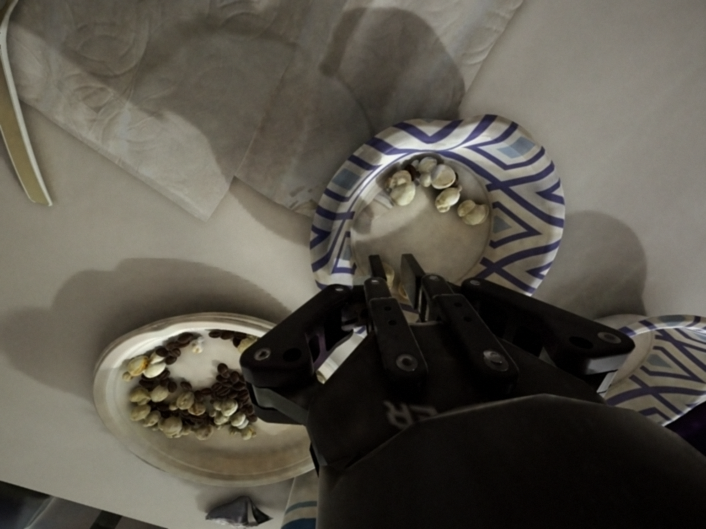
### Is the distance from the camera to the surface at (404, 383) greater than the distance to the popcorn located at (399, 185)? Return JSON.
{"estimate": false}

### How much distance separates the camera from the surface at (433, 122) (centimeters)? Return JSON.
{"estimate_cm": 11.8}

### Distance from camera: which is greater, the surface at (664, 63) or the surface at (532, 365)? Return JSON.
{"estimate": "surface at (664, 63)"}

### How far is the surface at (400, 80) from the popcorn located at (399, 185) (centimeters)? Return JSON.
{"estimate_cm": 5.7}

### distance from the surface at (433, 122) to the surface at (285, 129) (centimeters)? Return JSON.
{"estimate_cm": 8.4}

